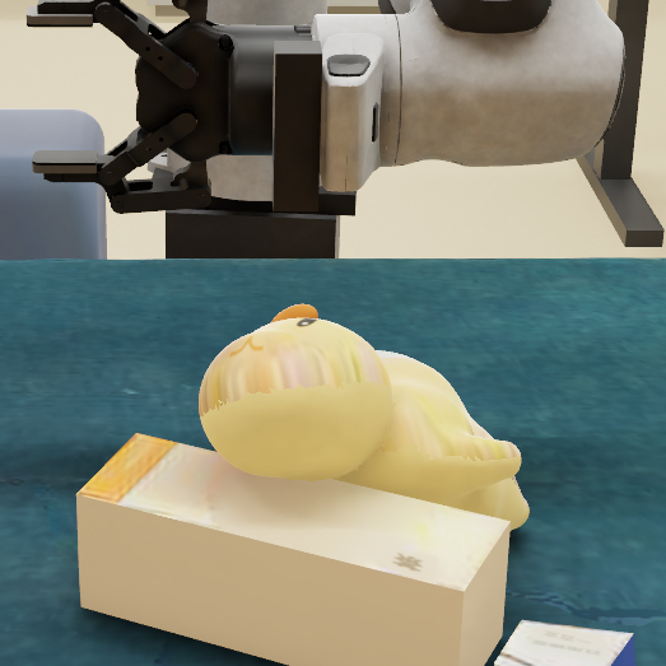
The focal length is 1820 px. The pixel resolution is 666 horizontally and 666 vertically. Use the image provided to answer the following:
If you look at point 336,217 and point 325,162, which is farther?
point 336,217

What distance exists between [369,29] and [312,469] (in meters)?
0.262

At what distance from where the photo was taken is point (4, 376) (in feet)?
3.939

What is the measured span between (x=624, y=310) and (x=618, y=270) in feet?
0.242

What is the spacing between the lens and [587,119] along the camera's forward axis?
103.2 cm

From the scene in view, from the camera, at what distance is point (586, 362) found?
1248mm

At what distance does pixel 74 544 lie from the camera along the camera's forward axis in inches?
39.92

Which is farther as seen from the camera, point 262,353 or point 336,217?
point 336,217

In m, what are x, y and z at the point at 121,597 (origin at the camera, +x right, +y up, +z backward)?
(-0.110, -0.137, -0.943)

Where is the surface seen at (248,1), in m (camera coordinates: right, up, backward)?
(-0.066, 0.260, -1.424)

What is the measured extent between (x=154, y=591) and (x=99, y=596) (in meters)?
0.035

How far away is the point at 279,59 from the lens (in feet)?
3.170

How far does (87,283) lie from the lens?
134.4 centimetres

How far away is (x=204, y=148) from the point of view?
1.055 metres

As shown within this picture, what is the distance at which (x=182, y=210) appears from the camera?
148.9cm

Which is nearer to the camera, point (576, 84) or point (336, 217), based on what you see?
point (576, 84)

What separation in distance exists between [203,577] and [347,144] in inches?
9.60
